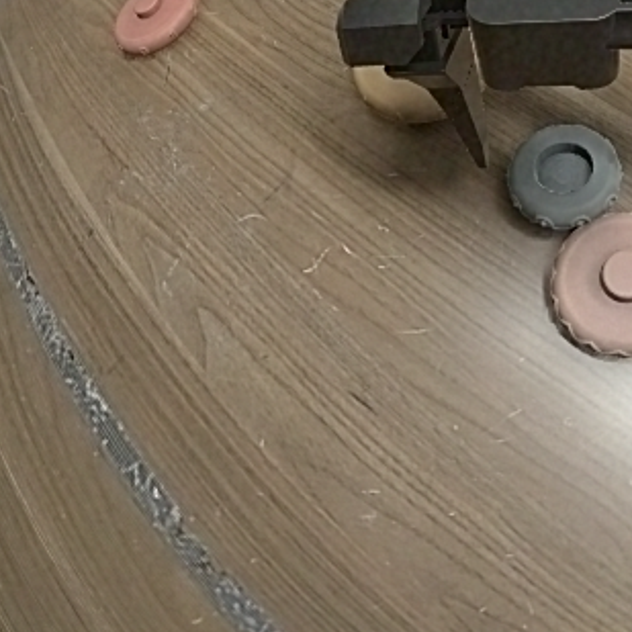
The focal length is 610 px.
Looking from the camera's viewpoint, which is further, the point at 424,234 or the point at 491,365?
the point at 424,234

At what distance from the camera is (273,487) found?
1.082 feet

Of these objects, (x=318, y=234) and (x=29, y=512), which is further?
(x=29, y=512)

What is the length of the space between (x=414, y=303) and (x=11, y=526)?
1.071ft

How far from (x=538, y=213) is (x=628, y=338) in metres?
0.078

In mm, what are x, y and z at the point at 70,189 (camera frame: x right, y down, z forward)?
(-198, -89, 453)

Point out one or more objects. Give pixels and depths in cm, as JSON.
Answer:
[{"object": "red disk", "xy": [152, 31], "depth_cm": 44.9}, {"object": "gray blue disk", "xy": [547, 187], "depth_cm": 29.4}]

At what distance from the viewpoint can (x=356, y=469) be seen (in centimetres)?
31.6

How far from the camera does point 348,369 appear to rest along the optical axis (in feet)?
1.087

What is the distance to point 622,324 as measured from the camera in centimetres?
26.5

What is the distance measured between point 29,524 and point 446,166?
0.371 metres

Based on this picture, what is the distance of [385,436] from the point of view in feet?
1.031

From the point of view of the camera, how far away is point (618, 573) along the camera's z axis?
0.831 ft

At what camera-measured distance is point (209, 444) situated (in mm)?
350

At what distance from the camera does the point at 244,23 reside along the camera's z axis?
436 millimetres

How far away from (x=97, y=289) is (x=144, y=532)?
0.167m

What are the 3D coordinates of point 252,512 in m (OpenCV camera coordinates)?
(-0.038, 0.111, 0.331)

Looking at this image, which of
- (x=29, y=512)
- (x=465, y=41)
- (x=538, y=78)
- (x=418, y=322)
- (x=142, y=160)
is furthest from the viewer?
(x=142, y=160)
